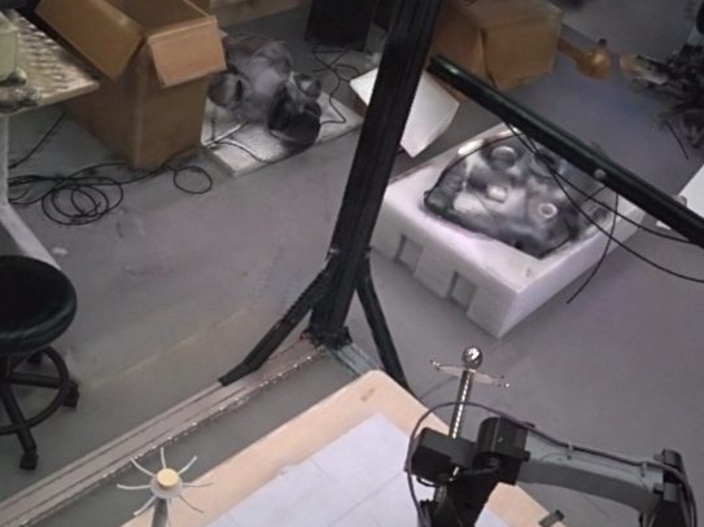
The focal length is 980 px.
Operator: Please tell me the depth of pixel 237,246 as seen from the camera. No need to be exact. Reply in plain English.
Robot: The camera's distance to pixel 237,246 comes out to 3.2 m.
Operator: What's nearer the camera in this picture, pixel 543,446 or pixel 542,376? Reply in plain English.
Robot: Pixel 543,446 and pixel 542,376 differ in depth, and the closer of them is pixel 543,446.
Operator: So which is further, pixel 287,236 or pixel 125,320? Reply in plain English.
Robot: Between pixel 287,236 and pixel 125,320, the object deeper in the scene is pixel 287,236.
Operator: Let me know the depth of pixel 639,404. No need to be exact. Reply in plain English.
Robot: Relative to the camera, pixel 639,404 sits at a depth of 3.1 m.
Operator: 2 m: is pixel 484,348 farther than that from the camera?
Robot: Yes
